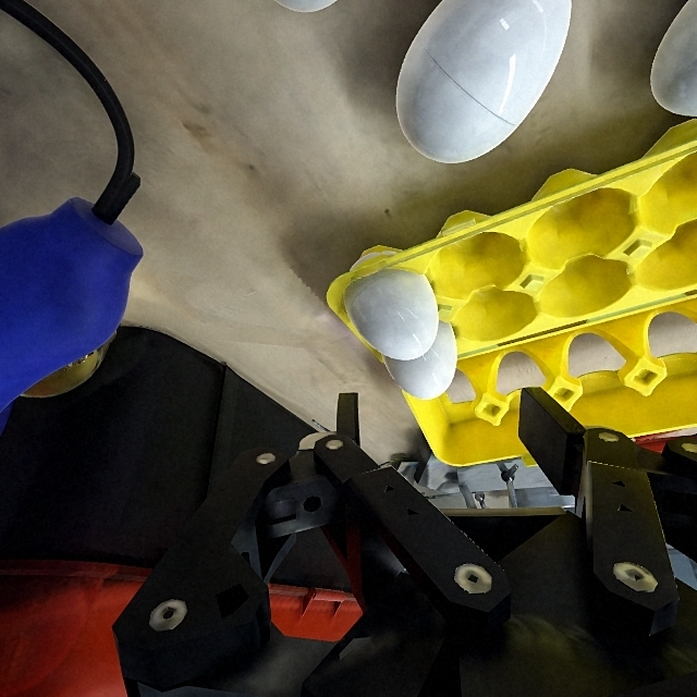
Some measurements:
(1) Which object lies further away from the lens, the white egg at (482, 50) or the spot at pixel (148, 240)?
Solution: the spot at pixel (148, 240)
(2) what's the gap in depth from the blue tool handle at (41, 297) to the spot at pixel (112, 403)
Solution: 4.0 inches
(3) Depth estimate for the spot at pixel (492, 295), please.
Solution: 10.5 inches
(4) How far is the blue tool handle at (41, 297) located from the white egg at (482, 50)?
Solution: 6.6 inches
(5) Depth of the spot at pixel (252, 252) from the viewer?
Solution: 9.6 inches
